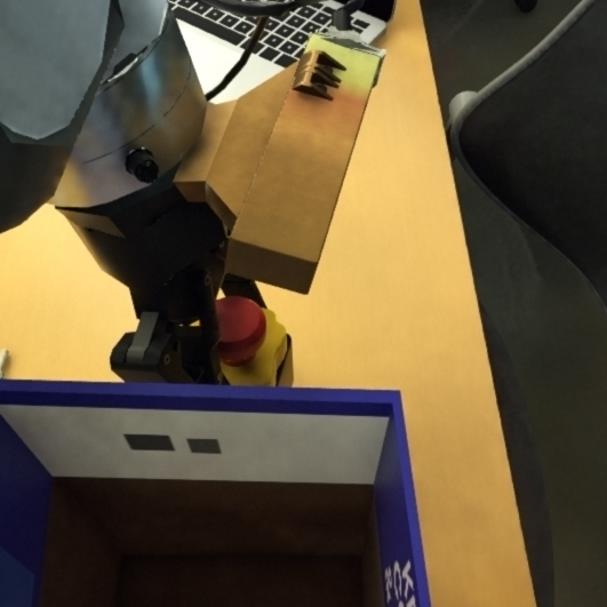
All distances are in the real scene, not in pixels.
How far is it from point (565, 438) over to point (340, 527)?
128.8 cm
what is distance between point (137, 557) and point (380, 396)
26.4 cm
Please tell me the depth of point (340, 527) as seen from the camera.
40.5 cm
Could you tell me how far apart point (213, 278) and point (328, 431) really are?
13.1 cm
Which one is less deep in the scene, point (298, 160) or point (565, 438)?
point (298, 160)
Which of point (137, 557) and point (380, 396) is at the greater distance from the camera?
point (137, 557)
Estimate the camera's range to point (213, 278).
38.6 cm
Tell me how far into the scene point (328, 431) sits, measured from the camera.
28.8 cm
